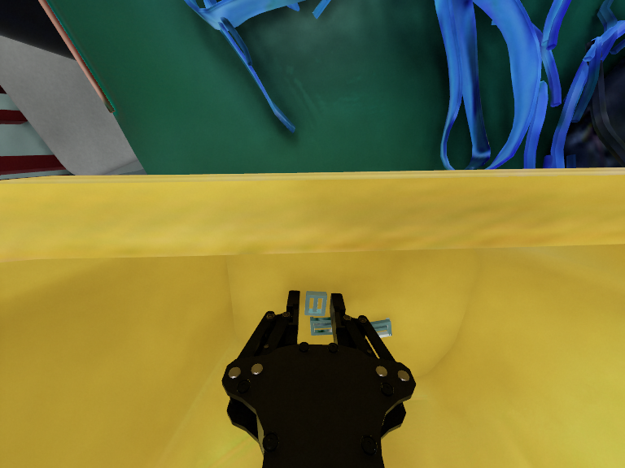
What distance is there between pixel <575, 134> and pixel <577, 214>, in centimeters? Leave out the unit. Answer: 16.7
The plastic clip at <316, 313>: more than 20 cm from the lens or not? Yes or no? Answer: No.
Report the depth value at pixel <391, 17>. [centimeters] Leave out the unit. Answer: 12.0
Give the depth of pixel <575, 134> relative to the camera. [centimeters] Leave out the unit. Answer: 13.5
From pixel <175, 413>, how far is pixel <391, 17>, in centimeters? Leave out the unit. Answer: 25.6
